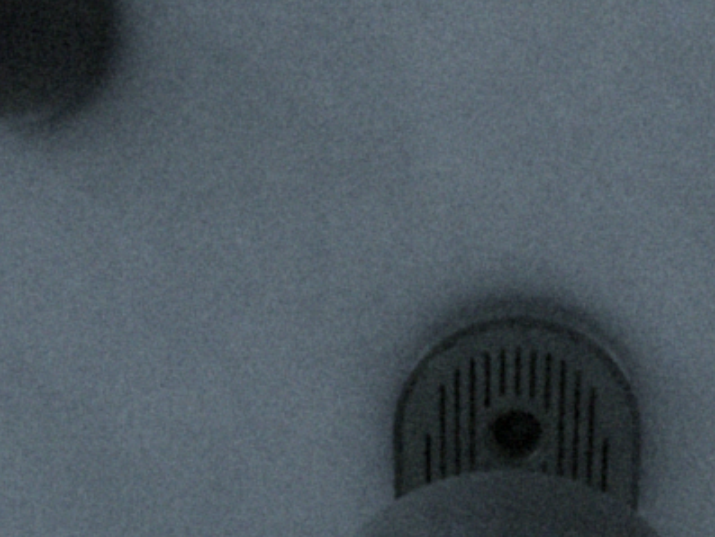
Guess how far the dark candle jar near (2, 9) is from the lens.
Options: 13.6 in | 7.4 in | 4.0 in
13.6 in
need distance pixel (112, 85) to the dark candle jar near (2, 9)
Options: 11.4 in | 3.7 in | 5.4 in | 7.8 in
3.7 in
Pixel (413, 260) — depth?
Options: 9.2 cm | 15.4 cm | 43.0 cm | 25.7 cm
43.0 cm
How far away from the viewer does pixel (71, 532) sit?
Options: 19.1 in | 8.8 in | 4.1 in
19.1 in
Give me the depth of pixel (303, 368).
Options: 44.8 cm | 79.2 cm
44.8 cm
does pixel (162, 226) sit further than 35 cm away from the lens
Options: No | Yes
Yes
